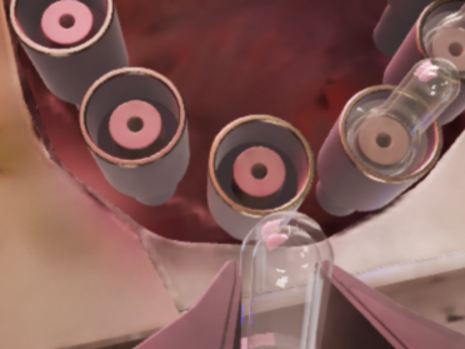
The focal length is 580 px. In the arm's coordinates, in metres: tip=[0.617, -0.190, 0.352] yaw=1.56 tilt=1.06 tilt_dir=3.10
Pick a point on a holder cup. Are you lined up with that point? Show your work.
Holder cup: pixel (135, 140)
Where the gripper would land, going straight down: (223, 329)
Offset right in the image: about -0.041 m
Offset up in the image: about 0.061 m
Image right, in the arm's axes = (cos(yaw), sin(yaw)) = (cos(1.56), sin(1.56)) = (0.011, 1.000)
Image up, in the arm's axes = (-sin(yaw), cos(yaw)) = (-1.000, 0.011)
Move = offset right * image right + offset up * image up = -0.041 * (0.011, 1.000) + 0.061 * (-1.000, 0.011) = (-0.061, -0.040) m
New position = tip + move = (0.617, -0.190) + (-0.061, -0.040) = (0.556, -0.230) m
Distance to move = sqrt((-0.061)^2 + (-0.040)^2) = 0.073 m
Lined up (within 0.02 m)? 0.073 >= 0.02, so no
